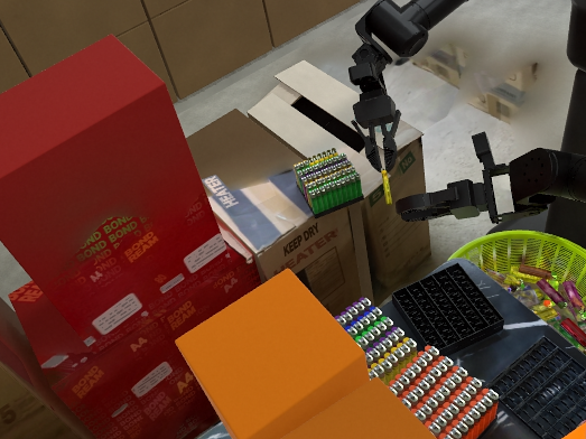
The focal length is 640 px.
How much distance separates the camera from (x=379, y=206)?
162.9 cm

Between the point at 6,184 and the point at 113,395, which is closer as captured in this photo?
the point at 6,184

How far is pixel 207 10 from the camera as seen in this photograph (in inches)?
102.11

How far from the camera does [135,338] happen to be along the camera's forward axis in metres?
1.379

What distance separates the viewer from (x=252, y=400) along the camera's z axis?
0.612 meters

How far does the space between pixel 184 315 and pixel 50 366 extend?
303 millimetres

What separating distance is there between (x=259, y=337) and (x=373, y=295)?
1231 millimetres

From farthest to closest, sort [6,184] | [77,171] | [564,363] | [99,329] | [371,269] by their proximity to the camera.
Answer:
[371,269], [99,329], [77,171], [6,184], [564,363]

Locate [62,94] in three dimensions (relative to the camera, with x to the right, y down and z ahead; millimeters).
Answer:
(-403, -218, 1101)

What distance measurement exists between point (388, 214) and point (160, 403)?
0.759m

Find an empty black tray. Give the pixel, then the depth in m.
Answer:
(440, 272), 1.036 m

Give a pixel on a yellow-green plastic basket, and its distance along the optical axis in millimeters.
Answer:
(492,237), 1415 millimeters

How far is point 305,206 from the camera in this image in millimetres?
1504

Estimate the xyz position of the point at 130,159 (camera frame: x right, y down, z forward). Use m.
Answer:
(-0.286, -0.106, 1.114)

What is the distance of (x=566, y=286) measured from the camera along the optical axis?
1.375 metres

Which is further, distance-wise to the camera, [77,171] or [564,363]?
[77,171]

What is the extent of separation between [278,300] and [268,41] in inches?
92.42

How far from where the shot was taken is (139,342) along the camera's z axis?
54.93 inches

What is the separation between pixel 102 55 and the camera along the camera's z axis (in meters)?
1.160
